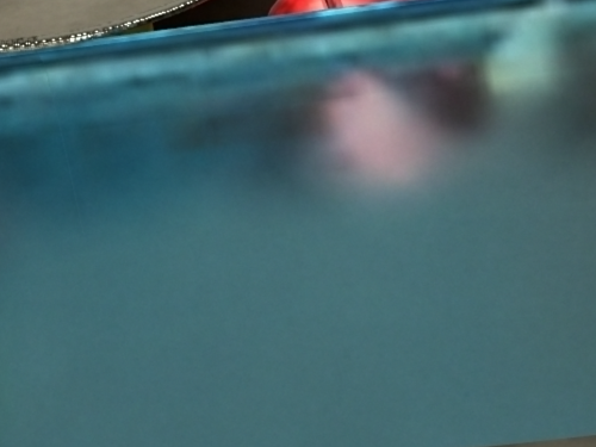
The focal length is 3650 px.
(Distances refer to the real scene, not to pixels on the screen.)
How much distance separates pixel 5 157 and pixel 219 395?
79 mm

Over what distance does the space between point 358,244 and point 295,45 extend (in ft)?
0.174

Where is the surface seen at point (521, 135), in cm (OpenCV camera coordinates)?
(5.1, -2.0, 82.7)

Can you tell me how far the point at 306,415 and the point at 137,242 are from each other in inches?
2.36

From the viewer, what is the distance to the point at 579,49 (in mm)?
816

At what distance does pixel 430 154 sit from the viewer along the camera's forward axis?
0.831 meters

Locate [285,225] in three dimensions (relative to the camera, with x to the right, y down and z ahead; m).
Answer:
(-0.003, 0.001, 0.842)

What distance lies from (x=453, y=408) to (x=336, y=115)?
81 mm

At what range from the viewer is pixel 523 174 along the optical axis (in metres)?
0.832

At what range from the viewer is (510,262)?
33.19 inches

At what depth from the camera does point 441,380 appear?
33.81 inches

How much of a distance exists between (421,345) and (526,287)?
0.095ft

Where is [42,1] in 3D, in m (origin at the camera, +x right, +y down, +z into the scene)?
(-0.059, -0.051, 0.844)

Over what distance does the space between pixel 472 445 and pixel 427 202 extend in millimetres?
66

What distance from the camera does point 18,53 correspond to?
0.820 metres

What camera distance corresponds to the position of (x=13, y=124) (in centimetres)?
83.4

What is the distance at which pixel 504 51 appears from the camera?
817 mm

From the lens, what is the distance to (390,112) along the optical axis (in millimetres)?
827
